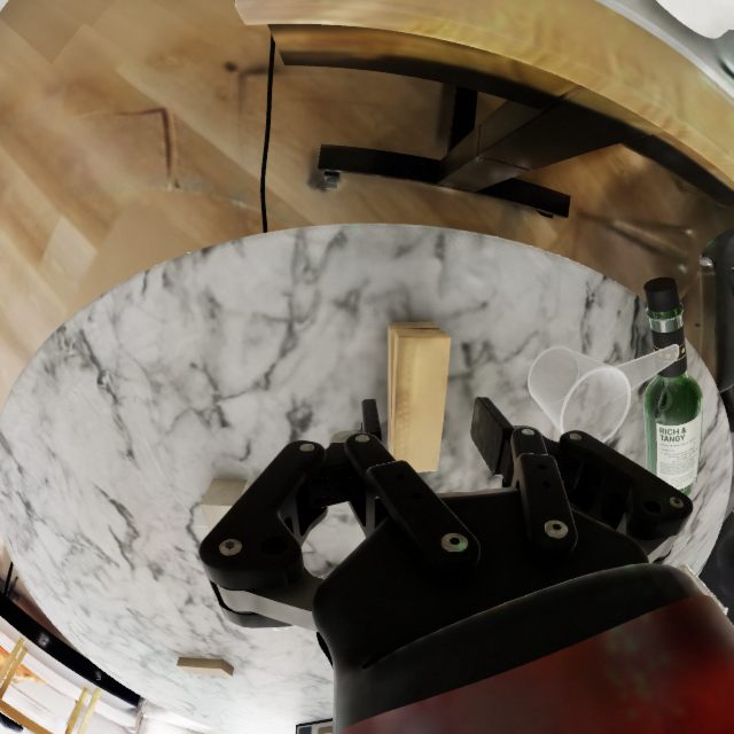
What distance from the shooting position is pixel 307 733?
38.2 centimetres

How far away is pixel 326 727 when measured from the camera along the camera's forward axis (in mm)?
379

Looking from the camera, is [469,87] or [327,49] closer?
[327,49]

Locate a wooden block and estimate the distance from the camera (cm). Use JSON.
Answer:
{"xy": [422, 407], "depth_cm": 17.7}

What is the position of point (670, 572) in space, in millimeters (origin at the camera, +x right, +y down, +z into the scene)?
(45, 30, 34)

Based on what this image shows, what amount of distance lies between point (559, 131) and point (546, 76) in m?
0.106

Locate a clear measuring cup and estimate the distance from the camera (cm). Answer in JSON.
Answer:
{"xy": [595, 395], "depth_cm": 18.6}

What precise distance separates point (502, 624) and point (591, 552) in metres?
0.052

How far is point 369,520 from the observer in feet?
0.337

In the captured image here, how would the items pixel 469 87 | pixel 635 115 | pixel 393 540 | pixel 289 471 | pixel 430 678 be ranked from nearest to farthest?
pixel 430 678 < pixel 393 540 < pixel 289 471 < pixel 635 115 < pixel 469 87

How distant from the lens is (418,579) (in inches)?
2.63

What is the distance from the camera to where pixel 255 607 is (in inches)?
2.73

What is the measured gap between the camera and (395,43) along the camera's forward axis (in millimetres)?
201

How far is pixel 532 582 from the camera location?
0.206 feet

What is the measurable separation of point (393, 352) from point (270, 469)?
9.9 cm

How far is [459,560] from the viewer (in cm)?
6.4

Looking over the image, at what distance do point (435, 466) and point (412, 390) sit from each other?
0.155 ft

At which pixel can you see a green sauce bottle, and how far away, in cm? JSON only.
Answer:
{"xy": [666, 398], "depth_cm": 18.0}

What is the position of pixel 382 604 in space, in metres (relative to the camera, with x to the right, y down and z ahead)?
(0.003, 0.047, 0.061)

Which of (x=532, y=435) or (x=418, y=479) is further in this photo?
(x=532, y=435)
